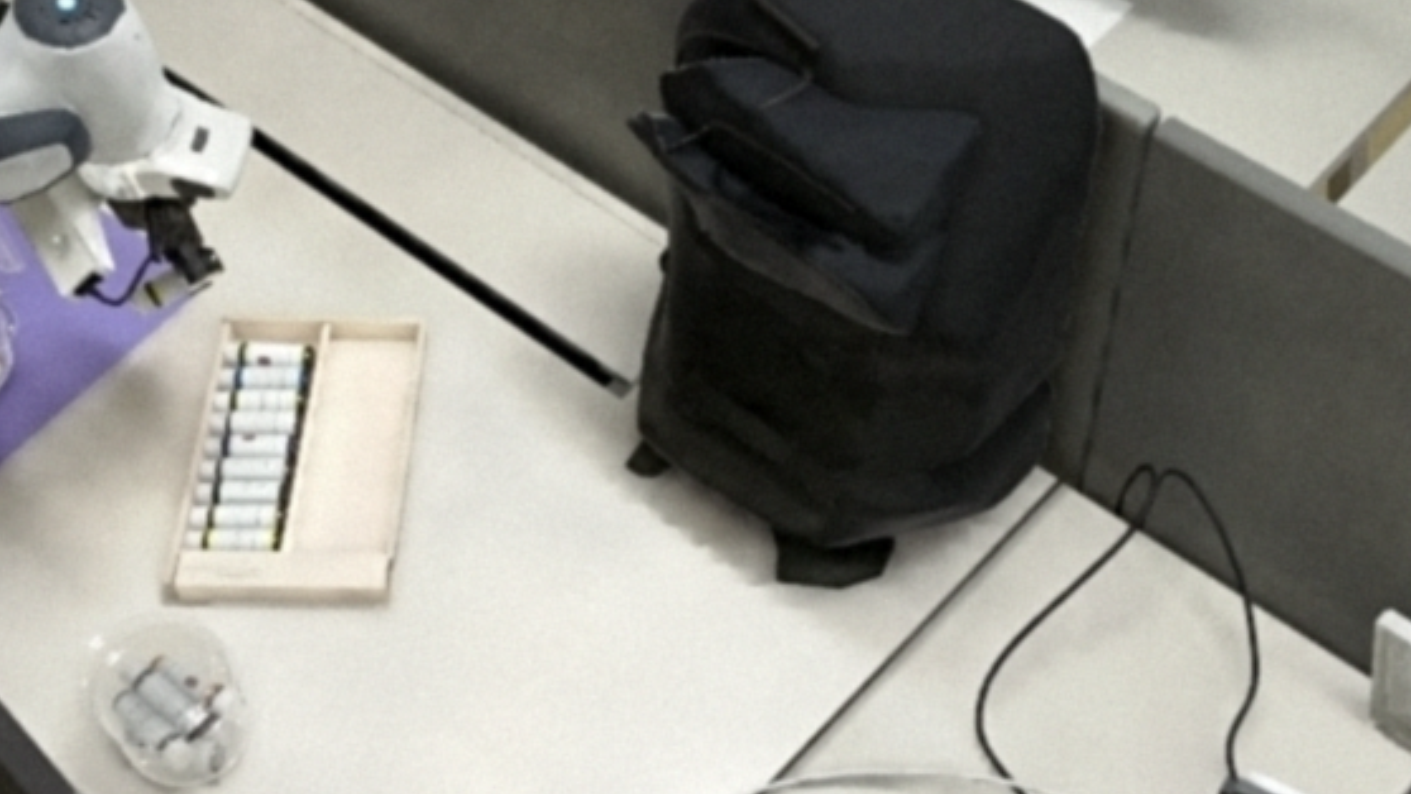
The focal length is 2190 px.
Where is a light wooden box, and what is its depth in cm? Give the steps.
Location: (362, 357)
Edges: (194, 442), (409, 473)
Apparent size = sqrt((409 - 194)**2 + (473 - 442)**2) = 217 px
Physical size ~ 18.9 cm
Depth = focal length * physical size / apparent size = 2190 * 18.9 / 217 = 190.7 cm
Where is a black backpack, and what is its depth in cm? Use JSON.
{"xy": [914, 173], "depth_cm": 146.6}
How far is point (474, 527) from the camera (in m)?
1.830
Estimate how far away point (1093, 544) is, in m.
1.789
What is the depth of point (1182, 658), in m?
1.727
